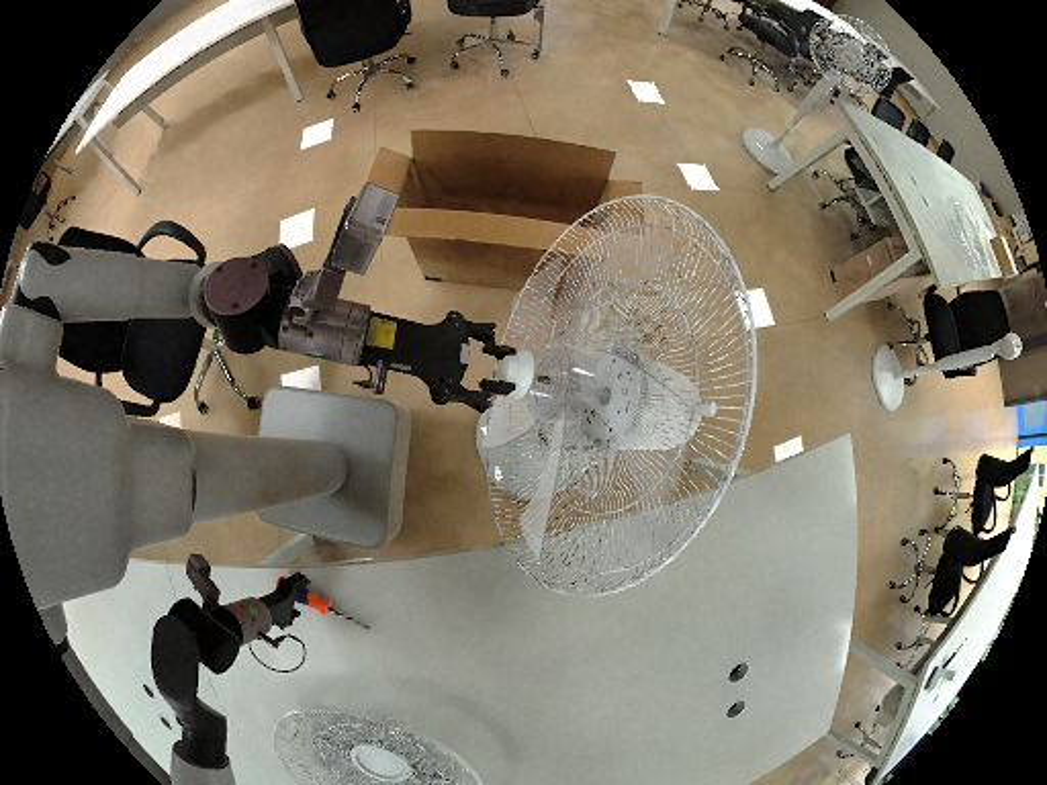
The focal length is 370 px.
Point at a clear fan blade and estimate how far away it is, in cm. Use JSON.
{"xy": [589, 383], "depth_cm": 34.3}
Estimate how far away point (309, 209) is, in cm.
140.8
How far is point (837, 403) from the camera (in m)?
1.43
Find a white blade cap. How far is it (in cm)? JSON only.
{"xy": [522, 379], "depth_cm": 35.6}
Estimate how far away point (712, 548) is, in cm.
56.5
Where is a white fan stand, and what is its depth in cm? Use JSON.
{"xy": [499, 463], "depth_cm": 125.4}
